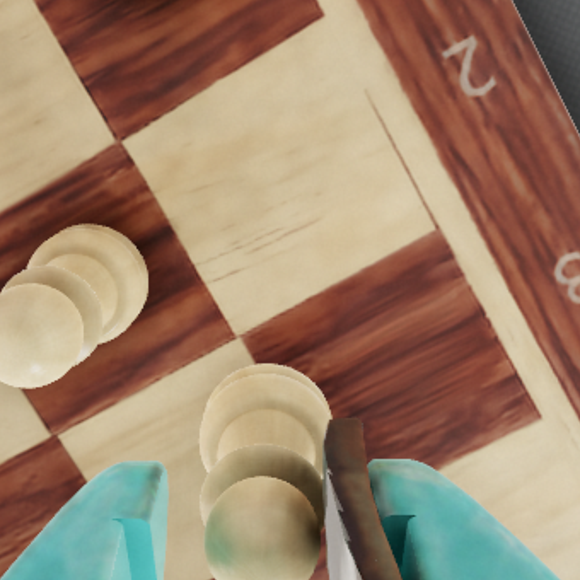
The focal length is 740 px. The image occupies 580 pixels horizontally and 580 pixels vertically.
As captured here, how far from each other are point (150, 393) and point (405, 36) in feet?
0.192

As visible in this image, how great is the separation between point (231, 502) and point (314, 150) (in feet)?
0.161

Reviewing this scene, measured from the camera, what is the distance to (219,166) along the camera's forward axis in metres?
0.096

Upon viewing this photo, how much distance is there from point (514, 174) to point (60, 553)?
0.071 meters

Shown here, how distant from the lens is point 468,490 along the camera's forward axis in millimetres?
108

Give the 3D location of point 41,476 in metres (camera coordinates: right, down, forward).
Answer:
(-0.036, 0.027, 0.108)

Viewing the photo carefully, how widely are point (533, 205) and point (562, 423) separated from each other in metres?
0.031

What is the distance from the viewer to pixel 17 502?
10.9 centimetres

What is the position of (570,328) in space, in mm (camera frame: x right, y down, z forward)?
(37, 5, 101)

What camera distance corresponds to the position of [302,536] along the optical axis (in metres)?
0.062

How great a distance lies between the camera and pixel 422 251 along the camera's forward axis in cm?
9.9

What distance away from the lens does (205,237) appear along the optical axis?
9.9cm

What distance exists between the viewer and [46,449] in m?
0.107

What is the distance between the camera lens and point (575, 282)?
0.327 ft
